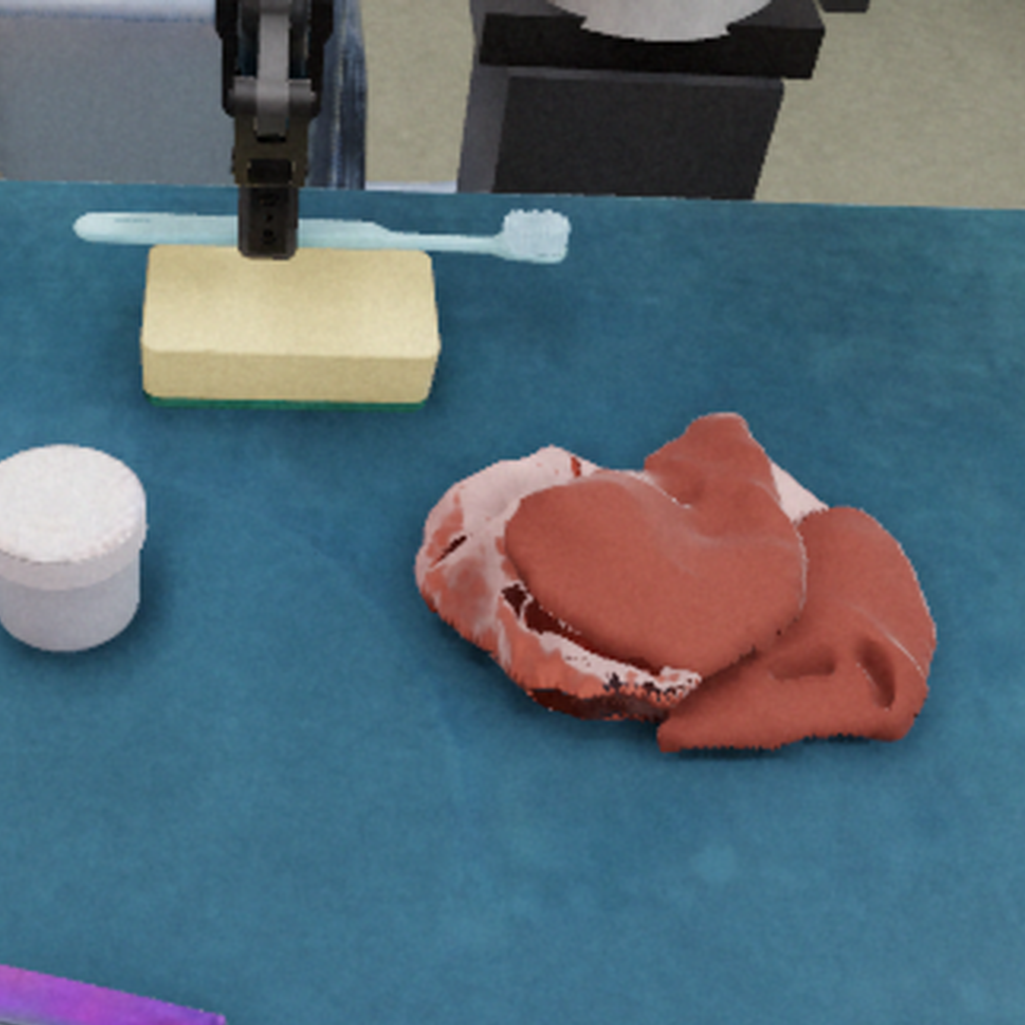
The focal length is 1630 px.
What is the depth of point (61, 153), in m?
0.892
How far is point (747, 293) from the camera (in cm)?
69.6
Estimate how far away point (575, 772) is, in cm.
51.7
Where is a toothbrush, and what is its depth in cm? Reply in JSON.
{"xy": [531, 230], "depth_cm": 60.8}
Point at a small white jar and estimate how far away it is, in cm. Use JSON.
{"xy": [109, 614], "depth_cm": 53.1}
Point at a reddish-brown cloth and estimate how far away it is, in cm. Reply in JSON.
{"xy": [706, 591], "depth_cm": 52.6}
